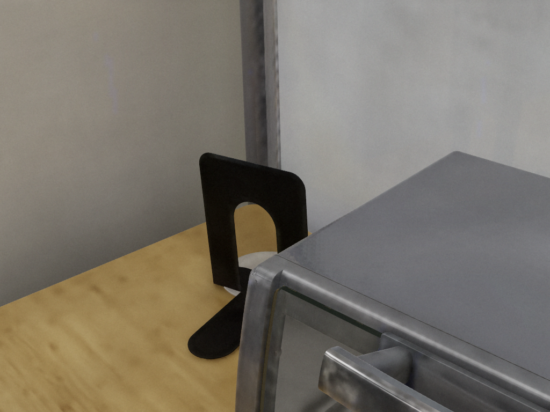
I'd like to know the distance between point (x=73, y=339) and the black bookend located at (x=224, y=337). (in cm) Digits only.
14.6

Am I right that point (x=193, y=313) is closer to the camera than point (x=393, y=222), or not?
nope

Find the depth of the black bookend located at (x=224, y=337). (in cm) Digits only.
84.0

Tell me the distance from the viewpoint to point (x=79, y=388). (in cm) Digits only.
79.0

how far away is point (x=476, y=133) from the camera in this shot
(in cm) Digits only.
82.9

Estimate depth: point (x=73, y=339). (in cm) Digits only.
85.4

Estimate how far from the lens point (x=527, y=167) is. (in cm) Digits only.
79.5

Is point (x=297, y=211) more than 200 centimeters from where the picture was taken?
nope

